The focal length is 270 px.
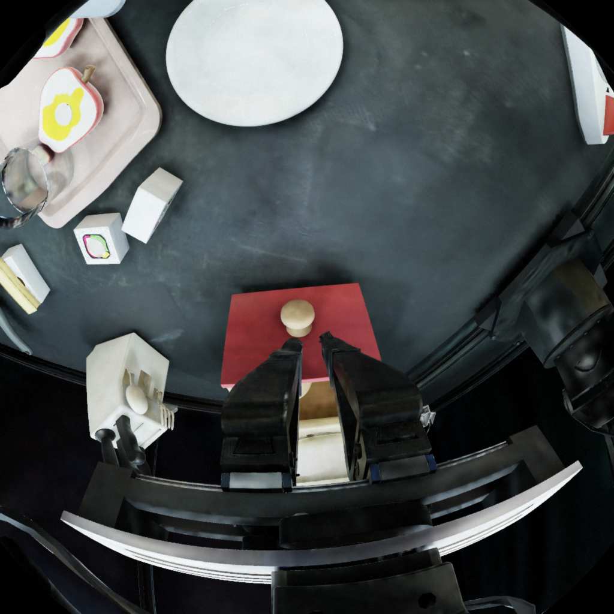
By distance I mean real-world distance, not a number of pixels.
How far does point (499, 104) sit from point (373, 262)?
0.587 feet

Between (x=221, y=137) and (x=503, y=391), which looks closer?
(x=221, y=137)

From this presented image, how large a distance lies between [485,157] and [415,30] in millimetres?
112

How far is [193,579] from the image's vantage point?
0.226 m

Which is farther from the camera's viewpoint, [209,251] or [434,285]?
[434,285]

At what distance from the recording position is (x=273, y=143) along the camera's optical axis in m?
0.149

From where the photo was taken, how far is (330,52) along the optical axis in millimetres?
99

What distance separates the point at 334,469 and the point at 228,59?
1.051 ft

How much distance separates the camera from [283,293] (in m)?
0.228

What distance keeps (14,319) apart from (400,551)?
52.0 centimetres

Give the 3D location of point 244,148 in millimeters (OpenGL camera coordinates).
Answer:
(-40, 103, -149)

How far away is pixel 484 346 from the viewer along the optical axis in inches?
15.18

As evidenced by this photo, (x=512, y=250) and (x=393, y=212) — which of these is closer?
(x=393, y=212)

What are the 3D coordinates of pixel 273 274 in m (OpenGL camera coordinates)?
(-0.030, 0.029, -0.234)

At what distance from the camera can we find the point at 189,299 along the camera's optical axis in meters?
0.248

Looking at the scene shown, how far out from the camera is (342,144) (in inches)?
6.01

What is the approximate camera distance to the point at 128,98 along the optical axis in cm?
10.4
